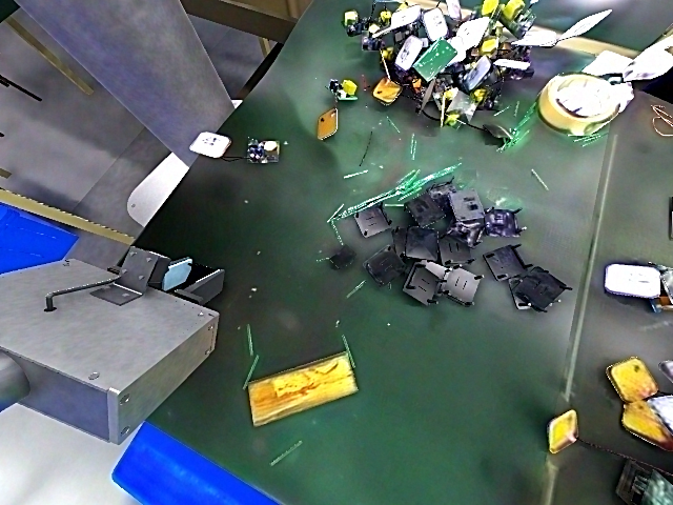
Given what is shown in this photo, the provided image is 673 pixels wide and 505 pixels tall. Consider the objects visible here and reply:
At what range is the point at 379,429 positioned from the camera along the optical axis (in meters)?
0.246

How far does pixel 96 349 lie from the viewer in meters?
0.135

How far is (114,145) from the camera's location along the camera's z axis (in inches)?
49.78

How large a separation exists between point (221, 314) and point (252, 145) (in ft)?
0.841

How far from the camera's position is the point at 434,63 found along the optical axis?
30.9cm

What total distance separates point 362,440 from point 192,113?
0.514 metres

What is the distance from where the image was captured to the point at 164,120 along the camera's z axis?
34.6 centimetres

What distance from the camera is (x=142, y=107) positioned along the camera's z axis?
0.325 meters

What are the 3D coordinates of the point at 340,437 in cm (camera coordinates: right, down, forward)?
(0.4, 20.5, 24.5)

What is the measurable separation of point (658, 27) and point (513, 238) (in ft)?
1.813

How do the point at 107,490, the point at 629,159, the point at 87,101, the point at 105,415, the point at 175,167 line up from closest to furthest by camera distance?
the point at 105,415 < the point at 629,159 < the point at 175,167 < the point at 107,490 < the point at 87,101

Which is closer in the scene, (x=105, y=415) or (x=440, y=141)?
(x=105, y=415)

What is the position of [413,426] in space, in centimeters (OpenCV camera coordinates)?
(8.6, 19.4, 24.6)

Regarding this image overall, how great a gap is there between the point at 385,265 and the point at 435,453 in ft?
0.695

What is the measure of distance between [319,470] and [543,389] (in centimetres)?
26.7

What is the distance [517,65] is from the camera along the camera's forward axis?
11.47 inches

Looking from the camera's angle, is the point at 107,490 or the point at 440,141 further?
the point at 107,490

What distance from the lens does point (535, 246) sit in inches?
11.75

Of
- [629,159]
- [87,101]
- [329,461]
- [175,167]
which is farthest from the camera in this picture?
[87,101]

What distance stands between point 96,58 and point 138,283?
0.293 meters

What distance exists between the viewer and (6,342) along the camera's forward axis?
0.409 ft

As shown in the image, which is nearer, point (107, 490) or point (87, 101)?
point (107, 490)

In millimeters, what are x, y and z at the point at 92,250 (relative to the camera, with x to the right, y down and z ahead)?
(-1210, -8, 1090)
